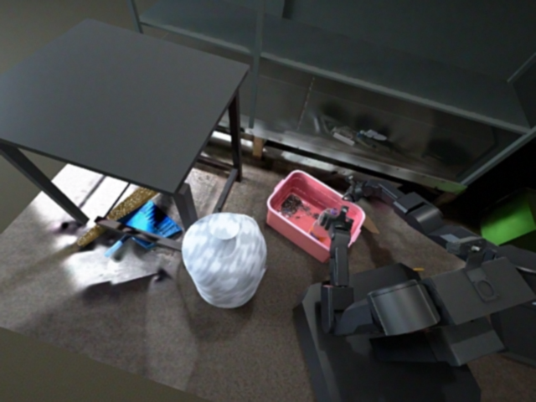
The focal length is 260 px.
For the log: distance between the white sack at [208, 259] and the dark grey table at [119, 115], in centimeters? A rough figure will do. 56 centimetres
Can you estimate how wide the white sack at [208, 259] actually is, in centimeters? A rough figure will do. 28 centimetres
